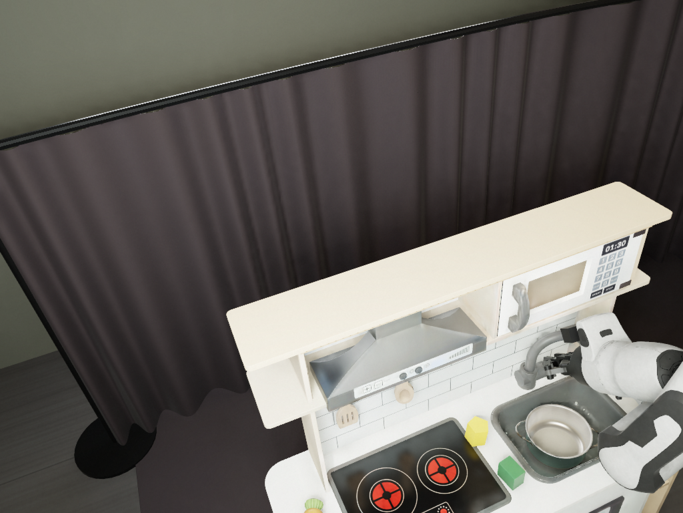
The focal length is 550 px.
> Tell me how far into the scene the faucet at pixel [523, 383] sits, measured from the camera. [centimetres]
111.9
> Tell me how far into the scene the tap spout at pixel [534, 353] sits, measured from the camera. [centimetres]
108.0
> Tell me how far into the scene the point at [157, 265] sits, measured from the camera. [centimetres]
155.7
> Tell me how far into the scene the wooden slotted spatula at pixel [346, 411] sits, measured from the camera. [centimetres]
98.3
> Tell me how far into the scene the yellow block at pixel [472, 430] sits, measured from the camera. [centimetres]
102.7
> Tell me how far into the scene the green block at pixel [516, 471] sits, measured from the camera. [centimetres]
96.0
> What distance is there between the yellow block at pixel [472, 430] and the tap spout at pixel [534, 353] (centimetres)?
19.7
